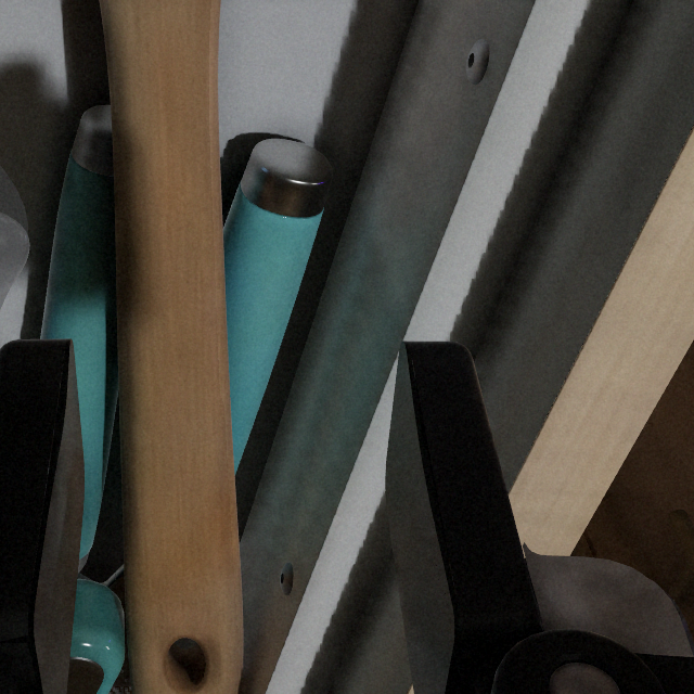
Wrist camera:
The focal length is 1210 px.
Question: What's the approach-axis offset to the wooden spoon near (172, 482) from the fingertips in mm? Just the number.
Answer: 96

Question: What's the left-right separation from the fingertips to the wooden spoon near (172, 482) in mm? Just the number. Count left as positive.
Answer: +12

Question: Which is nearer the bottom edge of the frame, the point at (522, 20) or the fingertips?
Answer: the fingertips

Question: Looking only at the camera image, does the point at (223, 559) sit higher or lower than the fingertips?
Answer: lower

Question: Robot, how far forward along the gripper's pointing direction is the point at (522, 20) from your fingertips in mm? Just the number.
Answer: 90

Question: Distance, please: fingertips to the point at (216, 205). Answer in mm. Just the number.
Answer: 112

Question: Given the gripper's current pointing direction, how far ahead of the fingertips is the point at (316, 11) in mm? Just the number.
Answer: 138

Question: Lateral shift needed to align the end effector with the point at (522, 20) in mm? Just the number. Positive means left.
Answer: -47

